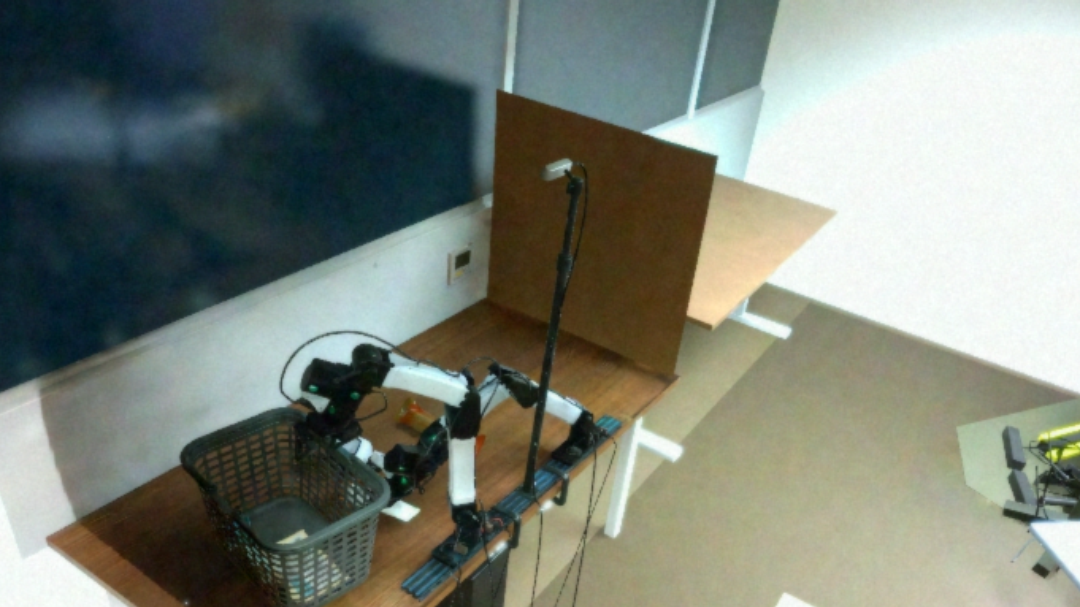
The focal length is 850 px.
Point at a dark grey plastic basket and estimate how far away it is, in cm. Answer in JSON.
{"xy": [297, 515], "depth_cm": 209.2}
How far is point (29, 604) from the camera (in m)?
2.019
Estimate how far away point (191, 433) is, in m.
2.232
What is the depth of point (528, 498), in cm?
224.0
